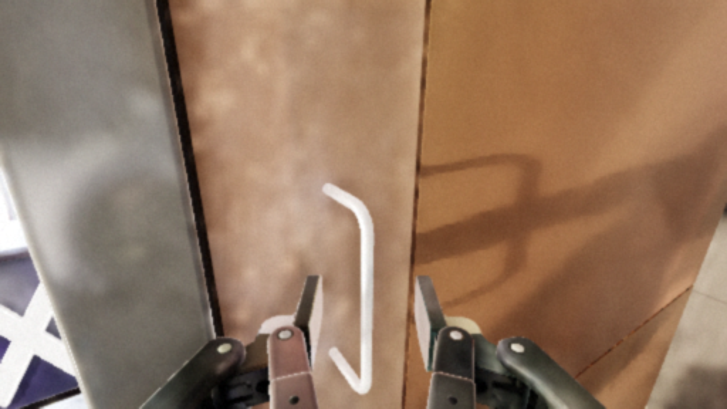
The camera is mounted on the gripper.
Need depth of the spot at (x=7, y=315) from the camera. I need it in inches. Reply in plain English.
I'd estimate 7 in.
What is the depth value of the spot at (x=23, y=51), in inches? Reply in plain English.
Maybe 3 in.
What distance separates the spot at (x=195, y=127) from the camera, in inches? Reply in plain English.
Estimated at 5 in.
